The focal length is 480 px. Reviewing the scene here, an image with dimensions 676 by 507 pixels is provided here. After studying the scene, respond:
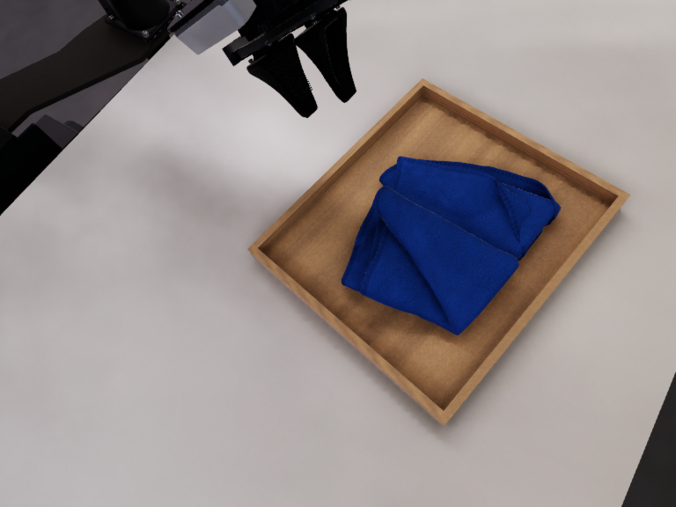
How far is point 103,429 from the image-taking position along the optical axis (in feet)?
1.546

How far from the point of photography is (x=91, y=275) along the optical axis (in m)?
0.547

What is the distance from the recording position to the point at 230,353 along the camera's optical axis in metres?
0.485

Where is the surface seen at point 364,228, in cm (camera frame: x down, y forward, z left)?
(-2.6, 49.5, -2.8)

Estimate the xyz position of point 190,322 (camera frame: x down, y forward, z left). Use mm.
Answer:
(73, 505, 157)

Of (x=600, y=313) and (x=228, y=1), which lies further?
(x=600, y=313)

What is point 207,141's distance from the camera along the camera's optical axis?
0.605 meters

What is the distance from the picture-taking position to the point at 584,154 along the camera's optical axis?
522 mm

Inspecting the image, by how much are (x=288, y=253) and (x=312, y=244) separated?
0.028m

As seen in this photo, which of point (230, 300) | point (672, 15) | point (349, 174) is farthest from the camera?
point (672, 15)

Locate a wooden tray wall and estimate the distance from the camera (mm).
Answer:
(503,129), 520 mm

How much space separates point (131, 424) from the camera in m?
0.469

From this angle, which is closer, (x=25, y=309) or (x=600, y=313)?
(x=600, y=313)

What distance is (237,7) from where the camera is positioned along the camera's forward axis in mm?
321

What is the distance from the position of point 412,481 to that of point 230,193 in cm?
36.6

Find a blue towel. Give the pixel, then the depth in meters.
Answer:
[455,264], 0.439 meters

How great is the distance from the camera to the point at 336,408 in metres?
0.448

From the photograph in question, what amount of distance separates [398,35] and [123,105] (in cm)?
38.5

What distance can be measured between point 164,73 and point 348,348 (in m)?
0.472
